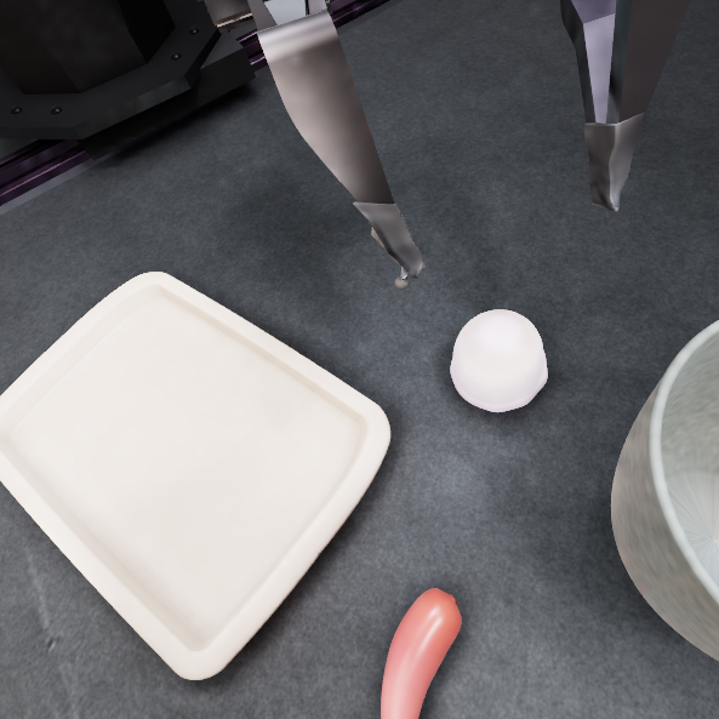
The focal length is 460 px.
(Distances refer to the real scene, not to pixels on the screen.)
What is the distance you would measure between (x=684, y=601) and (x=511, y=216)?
236 mm

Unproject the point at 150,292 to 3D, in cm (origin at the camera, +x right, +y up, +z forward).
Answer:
(-12.5, 3.9, 30.7)

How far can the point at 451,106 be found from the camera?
1.152 feet

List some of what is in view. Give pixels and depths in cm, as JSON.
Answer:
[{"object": "plate", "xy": [194, 546], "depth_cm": 22.1}, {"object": "red chile", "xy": [417, 634], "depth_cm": 16.2}]

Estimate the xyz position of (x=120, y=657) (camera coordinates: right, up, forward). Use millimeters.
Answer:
(-102, -133, 206)

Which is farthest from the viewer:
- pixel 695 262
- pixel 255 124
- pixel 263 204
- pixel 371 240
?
pixel 255 124

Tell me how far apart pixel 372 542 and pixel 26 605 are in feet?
0.555

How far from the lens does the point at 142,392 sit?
0.276 m

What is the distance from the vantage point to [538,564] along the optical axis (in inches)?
7.16

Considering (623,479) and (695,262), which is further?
(695,262)

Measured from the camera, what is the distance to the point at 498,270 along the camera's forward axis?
26.5 centimetres

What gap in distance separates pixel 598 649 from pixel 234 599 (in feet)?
0.506

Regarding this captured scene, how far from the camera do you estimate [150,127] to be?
38.8 cm

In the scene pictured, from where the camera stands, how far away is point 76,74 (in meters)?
0.368

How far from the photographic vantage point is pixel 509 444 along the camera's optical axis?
8.32 inches

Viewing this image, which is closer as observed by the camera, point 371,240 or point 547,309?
point 547,309

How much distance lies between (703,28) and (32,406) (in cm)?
52.5

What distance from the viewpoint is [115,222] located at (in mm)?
366
